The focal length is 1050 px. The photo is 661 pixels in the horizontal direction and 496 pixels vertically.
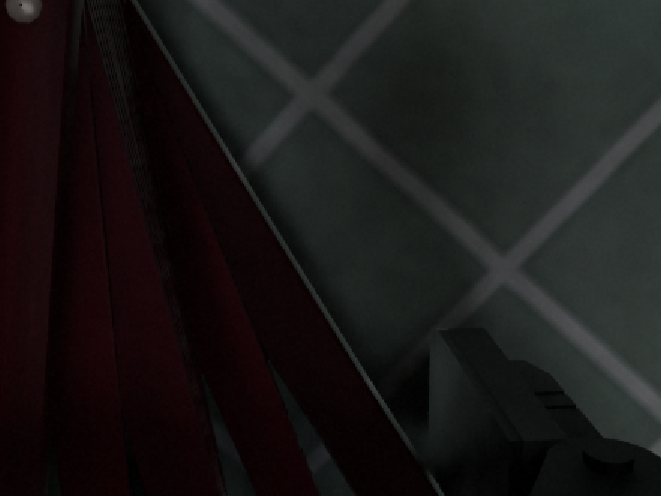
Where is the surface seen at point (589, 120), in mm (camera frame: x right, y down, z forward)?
(36, -18, 152)

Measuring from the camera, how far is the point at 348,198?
0.15m

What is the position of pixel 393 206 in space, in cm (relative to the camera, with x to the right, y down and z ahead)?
(0.9, -0.6, 15.3)

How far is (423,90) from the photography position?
148 mm

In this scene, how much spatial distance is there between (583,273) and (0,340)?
0.09 metres

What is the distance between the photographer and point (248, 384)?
0.489 ft

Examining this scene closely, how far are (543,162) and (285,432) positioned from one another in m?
0.05

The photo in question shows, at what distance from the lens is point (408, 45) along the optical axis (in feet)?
0.48

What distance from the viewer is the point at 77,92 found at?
0.12 m

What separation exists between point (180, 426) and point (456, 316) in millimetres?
48

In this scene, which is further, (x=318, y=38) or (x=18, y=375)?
(x=318, y=38)

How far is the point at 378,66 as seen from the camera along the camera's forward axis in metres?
0.15

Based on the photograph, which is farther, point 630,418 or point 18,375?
point 630,418

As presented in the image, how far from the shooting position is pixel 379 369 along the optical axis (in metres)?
0.16

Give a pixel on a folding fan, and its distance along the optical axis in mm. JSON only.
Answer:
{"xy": [123, 253], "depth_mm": 124}

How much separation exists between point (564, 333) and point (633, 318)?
0.01 m

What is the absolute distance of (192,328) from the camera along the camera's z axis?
147mm

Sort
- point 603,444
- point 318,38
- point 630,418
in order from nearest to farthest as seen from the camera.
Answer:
point 603,444 < point 318,38 < point 630,418
